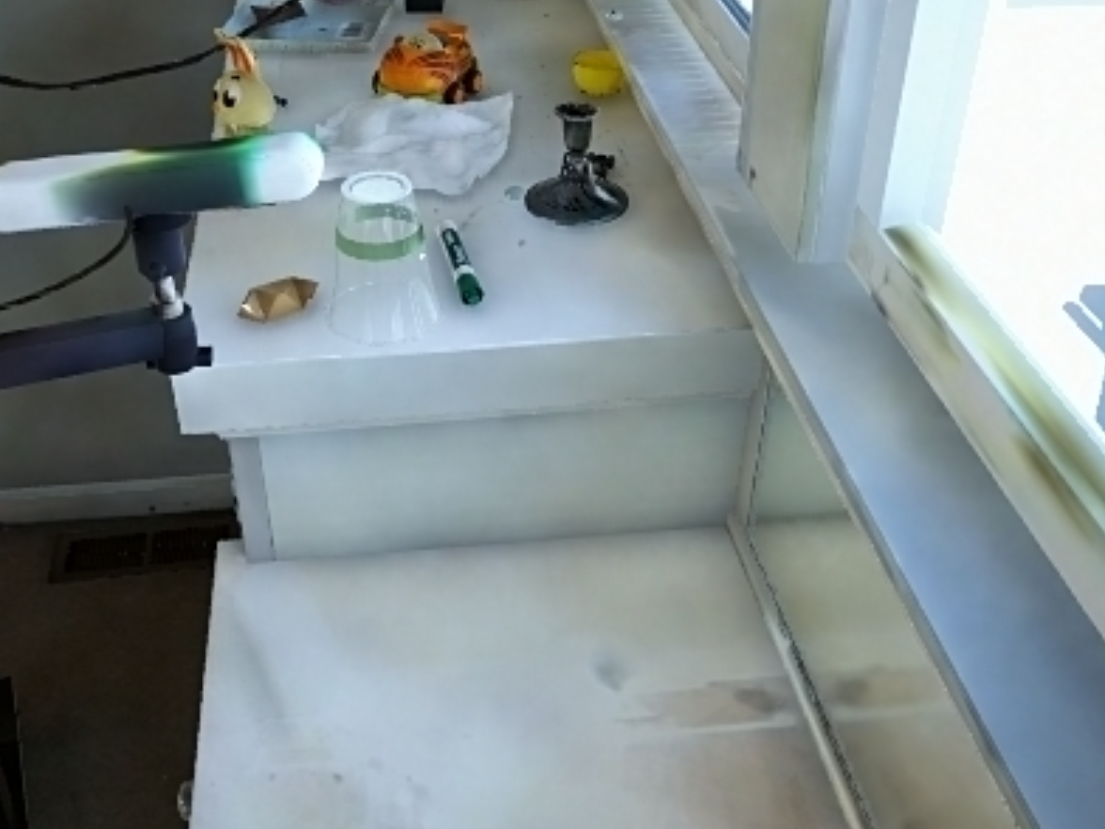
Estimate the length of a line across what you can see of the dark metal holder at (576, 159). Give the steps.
True size ~ 10.8 cm
Edge pixels: (576, 101), (576, 224)
Apparent size = 224 - 101 = 123 px
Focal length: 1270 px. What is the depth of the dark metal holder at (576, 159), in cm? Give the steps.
Distance from the camera = focal length * true size / apparent size = 1270 * 10.8 / 123 = 111.5 cm
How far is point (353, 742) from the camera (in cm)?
91.5
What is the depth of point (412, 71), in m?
1.291
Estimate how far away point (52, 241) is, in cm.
211.4
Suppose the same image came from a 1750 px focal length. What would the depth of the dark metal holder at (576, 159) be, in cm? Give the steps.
Distance from the camera = focal length * true size / apparent size = 1750 * 10.8 / 123 = 153.7 cm
